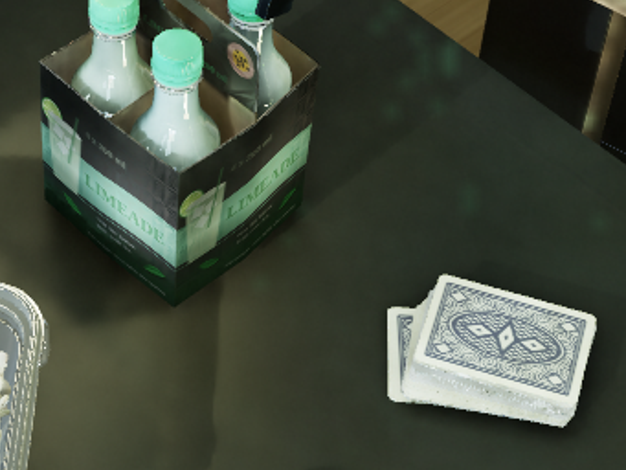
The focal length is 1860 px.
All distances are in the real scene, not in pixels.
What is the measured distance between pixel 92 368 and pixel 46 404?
34 mm

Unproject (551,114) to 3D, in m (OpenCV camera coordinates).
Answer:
(0.147, -0.074, 1.156)

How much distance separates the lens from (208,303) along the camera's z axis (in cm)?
104.1

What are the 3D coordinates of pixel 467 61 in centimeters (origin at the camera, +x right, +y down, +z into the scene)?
(9.8, -11.0, 118.1)

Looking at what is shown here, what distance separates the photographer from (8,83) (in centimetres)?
114.0

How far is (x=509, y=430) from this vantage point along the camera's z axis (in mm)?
1001

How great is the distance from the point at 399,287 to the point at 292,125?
0.376 feet

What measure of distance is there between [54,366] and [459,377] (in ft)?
0.717

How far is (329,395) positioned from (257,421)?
0.043 m

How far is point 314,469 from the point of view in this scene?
0.976 meters

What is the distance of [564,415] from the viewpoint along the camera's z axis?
3.277ft

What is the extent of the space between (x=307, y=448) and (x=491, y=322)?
0.125 meters

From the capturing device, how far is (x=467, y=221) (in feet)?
3.591

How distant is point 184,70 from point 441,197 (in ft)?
0.758

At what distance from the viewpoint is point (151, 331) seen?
1.026 metres

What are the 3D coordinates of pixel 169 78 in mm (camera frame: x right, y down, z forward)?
(-72, -79, 935)

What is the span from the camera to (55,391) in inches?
39.17

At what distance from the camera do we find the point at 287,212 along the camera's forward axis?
1079mm
